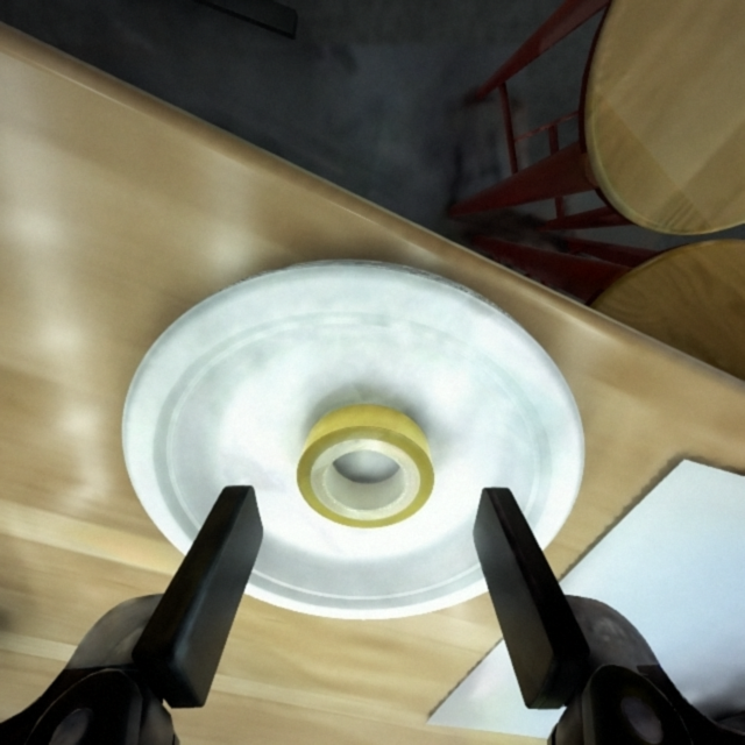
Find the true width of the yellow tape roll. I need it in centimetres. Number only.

4.4

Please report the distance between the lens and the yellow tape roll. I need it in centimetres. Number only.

9.2

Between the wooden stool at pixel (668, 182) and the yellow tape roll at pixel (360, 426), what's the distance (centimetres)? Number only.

49.5

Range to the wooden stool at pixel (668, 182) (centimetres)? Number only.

35.3

